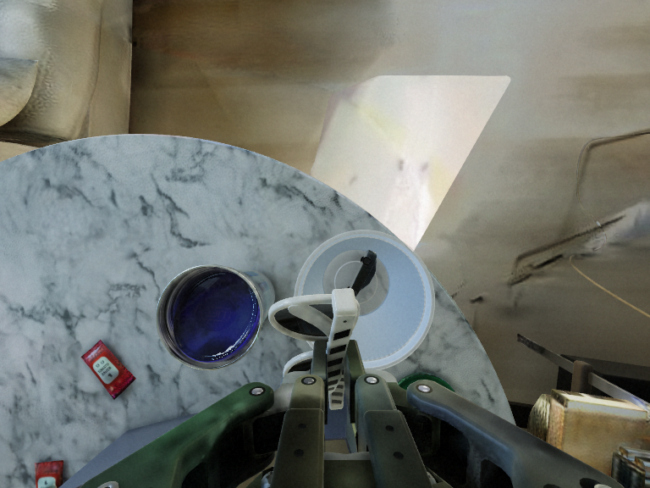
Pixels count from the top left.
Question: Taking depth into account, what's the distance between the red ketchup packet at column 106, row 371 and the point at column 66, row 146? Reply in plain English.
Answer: The segment joining the red ketchup packet at column 106, row 371 and the point at column 66, row 146 has a length of 31 centimeters.

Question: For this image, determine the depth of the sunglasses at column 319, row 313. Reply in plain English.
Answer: The distance from the camera to the sunglasses at column 319, row 313 is 13 centimeters.

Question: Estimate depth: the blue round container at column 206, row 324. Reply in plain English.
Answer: The depth of the blue round container at column 206, row 324 is 28 centimeters.

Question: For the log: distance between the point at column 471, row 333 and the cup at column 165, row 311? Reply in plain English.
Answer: Straight-line distance, the point at column 471, row 333 to the cup at column 165, row 311: 35 centimeters.

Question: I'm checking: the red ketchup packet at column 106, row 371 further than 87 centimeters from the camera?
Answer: no

